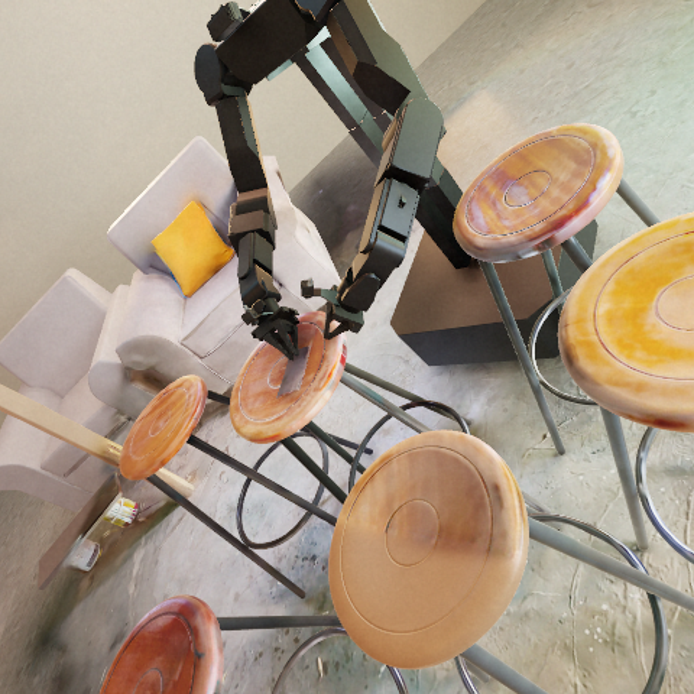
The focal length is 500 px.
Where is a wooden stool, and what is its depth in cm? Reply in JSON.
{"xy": [425, 590], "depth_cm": 60.2}
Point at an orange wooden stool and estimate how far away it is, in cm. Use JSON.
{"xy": [246, 402], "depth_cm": 113.3}
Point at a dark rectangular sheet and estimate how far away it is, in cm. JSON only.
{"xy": [294, 378], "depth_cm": 106.5}
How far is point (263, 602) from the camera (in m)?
1.818
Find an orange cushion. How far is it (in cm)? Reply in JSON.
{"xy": [188, 240], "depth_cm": 265.5}
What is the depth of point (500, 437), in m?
1.571
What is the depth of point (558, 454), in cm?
141.9
